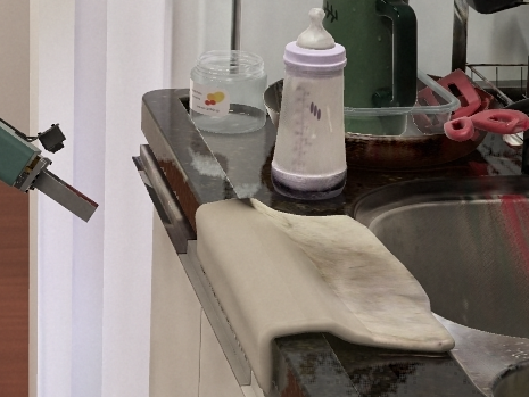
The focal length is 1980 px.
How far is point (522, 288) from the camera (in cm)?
201.5
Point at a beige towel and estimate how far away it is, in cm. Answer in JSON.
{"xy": [315, 291], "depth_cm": 162.4}
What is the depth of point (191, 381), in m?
2.016
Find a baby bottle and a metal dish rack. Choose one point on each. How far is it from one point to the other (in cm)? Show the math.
Baby bottle: at (300, 140), depth ≈ 189.6 cm
Metal dish rack: at (461, 36), depth ≈ 219.2 cm
Difference in the image plane ≈ 23.0 cm
Depth difference = 219.2 - 189.6 = 29.6 cm
Total distance = sqrt(difference in the image plane^2 + depth difference^2) = sqrt(23.0^2 + 29.6^2) = 37.5 cm
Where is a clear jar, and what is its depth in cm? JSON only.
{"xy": [242, 110], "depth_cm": 210.1}
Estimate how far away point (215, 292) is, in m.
1.751
